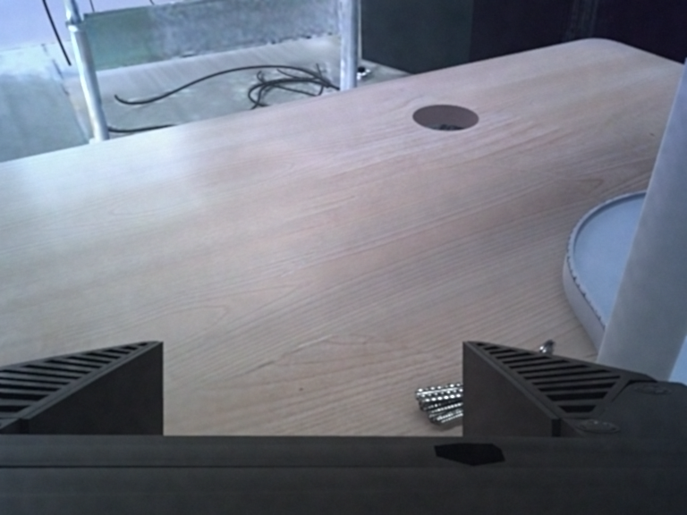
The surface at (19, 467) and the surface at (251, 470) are 0.009 m apart.
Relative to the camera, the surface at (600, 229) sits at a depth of 0.342 m.
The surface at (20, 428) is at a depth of 0.087 m.
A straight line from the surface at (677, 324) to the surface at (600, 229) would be 0.178 m long.
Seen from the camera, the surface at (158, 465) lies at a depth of 0.024 m.
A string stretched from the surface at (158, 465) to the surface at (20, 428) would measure 0.075 m.
